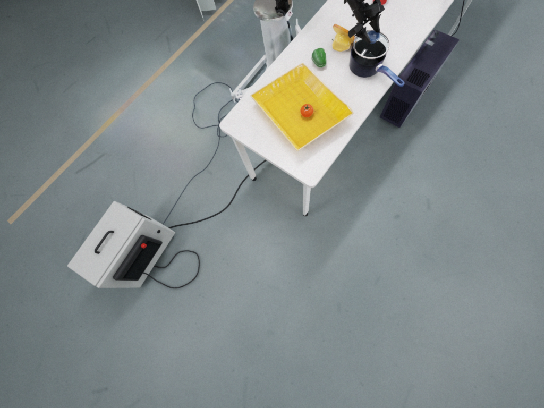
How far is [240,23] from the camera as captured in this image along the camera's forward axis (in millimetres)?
2596

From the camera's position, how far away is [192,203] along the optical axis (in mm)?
2094

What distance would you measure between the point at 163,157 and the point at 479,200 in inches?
95.42

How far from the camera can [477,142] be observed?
6.558 feet

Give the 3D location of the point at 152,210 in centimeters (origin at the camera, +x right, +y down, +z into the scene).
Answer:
(-94.2, 5.2, 211.0)

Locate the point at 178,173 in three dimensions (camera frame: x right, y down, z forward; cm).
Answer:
(-76.2, -25.0, 218.4)

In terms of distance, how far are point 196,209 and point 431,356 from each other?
185.0 centimetres

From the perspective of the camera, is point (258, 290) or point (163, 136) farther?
point (163, 136)

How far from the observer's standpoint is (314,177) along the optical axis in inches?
49.32

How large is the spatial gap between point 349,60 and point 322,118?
391 mm

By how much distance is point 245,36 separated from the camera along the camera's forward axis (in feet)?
8.330

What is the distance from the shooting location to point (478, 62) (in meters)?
2.196

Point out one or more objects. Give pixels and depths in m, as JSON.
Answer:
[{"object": "yellow bell pepper", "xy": [342, 45], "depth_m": 1.407}, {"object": "clear glass lid", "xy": [374, 48], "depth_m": 1.250}, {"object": "green bell pepper", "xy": [321, 60], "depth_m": 1.381}, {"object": "yellow basket", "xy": [288, 111], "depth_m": 1.358}, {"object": "control box", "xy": [137, 237], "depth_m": 1.631}]

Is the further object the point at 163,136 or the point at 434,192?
the point at 163,136

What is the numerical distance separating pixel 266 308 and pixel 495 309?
1.439 meters

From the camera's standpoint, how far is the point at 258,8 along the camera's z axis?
1.618 m

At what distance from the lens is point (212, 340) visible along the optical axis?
1.787 meters

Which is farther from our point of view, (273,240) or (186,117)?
(186,117)
